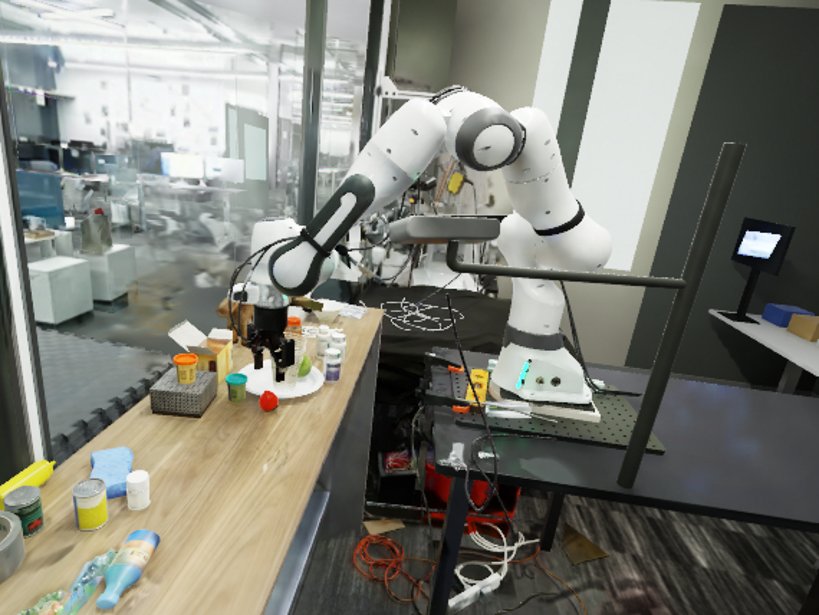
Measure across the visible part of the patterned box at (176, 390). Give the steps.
Physical size: about 14.3 cm
Edge pixels: (149, 388), (215, 394)
Apparent size = sqrt((215 - 149)^2 + (394 - 388)^2) = 66 px
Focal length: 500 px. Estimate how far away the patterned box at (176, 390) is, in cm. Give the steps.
Distance from the camera = focal length * physical size / apparent size = 500 * 14.3 / 66 = 108.3 cm
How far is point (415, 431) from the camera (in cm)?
113.3
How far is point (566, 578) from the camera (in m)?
2.141
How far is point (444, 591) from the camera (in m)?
1.354
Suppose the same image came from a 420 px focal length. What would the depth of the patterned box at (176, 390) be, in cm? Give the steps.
Distance from the camera = focal length * physical size / apparent size = 420 * 14.3 / 66 = 91.0 cm
